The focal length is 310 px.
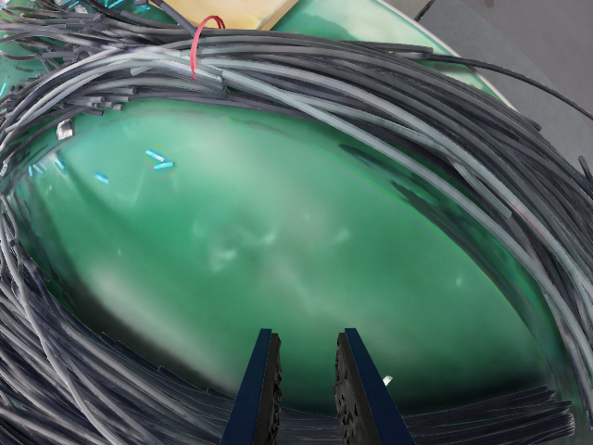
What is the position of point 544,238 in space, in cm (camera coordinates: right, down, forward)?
(9.7, 0.6, 9.2)

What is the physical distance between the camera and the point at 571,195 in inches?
4.61

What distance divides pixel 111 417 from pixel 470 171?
7.29 inches

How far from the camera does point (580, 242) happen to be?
0.379 feet

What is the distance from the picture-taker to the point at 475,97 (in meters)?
0.117

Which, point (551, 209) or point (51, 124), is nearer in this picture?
point (551, 209)

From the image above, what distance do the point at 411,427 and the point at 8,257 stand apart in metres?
0.234

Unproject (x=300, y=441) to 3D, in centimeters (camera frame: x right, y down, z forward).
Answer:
(0.2, 10.6, 12.2)

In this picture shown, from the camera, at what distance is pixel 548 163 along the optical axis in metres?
0.112

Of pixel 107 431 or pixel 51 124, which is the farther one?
pixel 51 124

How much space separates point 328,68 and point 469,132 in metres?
0.065

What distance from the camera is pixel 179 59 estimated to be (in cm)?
11.9

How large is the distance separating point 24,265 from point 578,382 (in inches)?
14.37

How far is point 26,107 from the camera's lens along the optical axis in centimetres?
12.8

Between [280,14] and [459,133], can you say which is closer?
[459,133]

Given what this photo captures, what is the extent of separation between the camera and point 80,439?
9.6 cm

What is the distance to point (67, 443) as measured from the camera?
0.091 m
